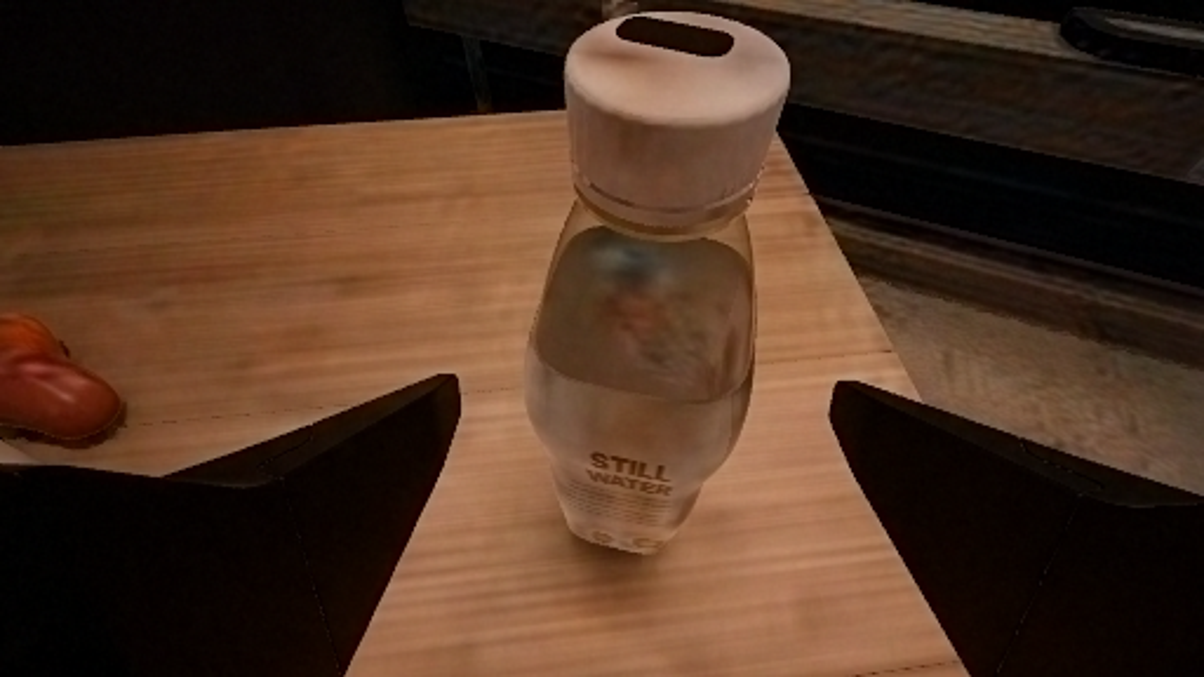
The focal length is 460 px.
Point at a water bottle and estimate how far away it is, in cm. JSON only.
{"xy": [633, 421], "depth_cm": 9.8}
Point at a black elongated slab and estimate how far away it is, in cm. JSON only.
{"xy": [1158, 48], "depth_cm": 50.5}
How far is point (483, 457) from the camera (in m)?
0.250
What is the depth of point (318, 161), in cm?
39.9
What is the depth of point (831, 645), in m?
0.201
